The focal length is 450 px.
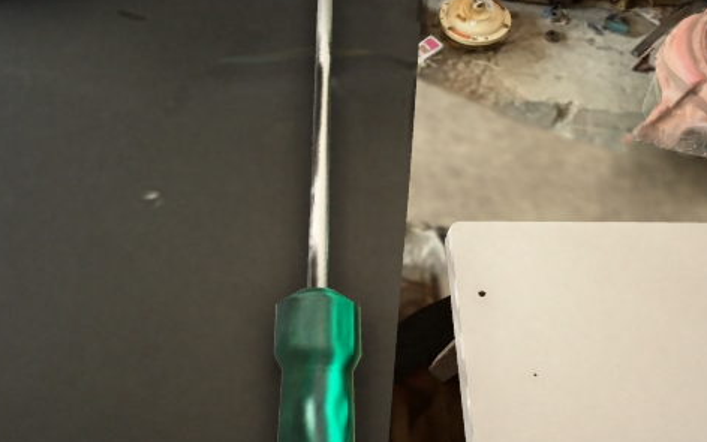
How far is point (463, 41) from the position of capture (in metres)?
1.122

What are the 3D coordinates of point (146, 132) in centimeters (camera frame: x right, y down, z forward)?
(-6.0, -2.5, 12.8)

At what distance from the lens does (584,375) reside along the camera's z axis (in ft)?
0.955

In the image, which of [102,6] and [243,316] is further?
[102,6]

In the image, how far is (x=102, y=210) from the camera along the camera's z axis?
117mm

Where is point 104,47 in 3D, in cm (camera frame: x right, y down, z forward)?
(-8.0, -5.6, 14.3)

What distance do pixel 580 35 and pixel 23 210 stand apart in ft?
4.455

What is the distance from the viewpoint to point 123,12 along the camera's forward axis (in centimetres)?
15.0

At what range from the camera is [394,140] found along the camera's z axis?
0.129m

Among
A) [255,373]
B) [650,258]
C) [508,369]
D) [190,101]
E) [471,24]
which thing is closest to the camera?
[255,373]

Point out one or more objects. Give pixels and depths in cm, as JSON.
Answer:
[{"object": "cream round cover", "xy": [484, 26], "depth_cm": 112.0}, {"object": "long green screwdriver", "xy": [331, 333], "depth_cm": 8.6}]

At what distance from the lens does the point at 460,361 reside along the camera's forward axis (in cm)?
29.8

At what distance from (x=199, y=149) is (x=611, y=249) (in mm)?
320

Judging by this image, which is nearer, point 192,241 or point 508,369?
point 192,241

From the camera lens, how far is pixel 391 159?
0.126 meters

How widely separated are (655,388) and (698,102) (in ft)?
2.729

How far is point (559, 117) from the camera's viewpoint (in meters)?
1.065

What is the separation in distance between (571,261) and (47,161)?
32.4 centimetres
